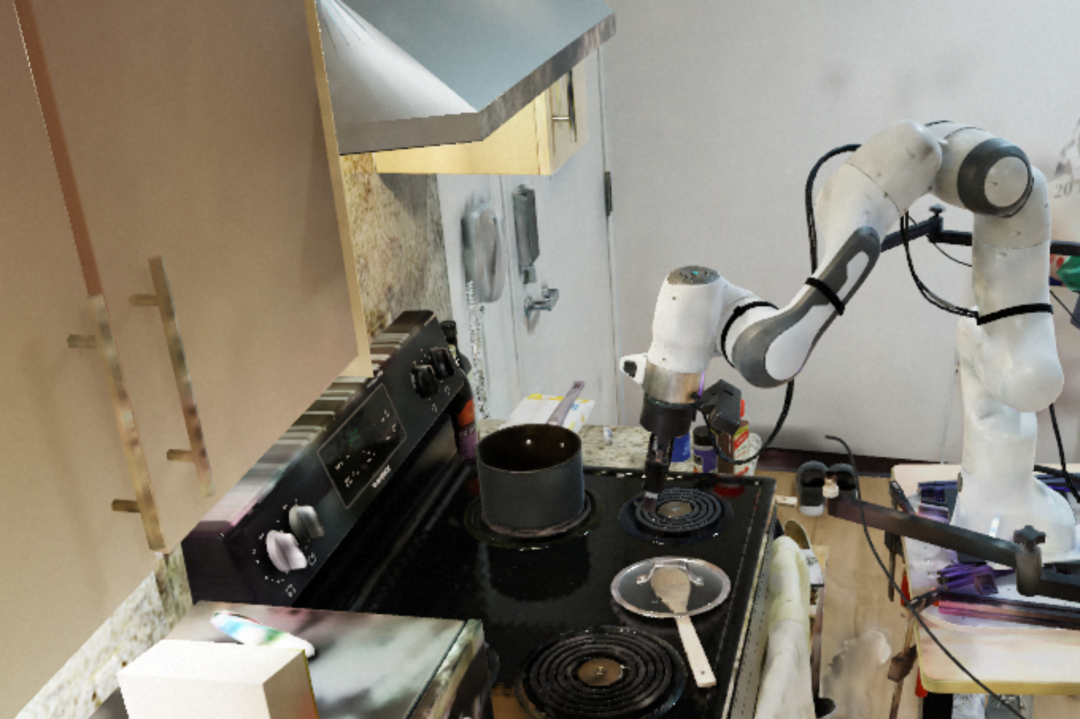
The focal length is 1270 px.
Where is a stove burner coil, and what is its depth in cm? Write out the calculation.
Location: (597, 688)
Edge pixels: (532, 674), (671, 674)
Size in the image = 671 - 532 = 139 px
Real size ≈ 18.9 cm
Depth = focal length × real size / size in the image = 1270 × 18.9 / 139 = 172.7 cm
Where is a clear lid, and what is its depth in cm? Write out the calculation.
Location: (677, 576)
Edge pixels: (611, 588), (730, 588)
Size in the image = 730 - 611 = 119 px
Real size ≈ 17.6 cm
Depth = focal length × real size / size in the image = 1270 × 17.6 / 119 = 187.8 cm
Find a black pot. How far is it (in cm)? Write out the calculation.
Location: (551, 478)
Edge pixels: (475, 455), (580, 455)
Size in the image = 580 - 475 = 105 px
Real size ≈ 18.0 cm
Depth = focal length × real size / size in the image = 1270 × 18.0 / 105 = 217.7 cm
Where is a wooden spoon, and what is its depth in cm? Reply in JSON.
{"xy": [702, 662], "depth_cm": 172.4}
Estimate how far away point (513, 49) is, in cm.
146.6
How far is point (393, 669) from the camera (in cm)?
138.3
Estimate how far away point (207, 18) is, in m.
1.034
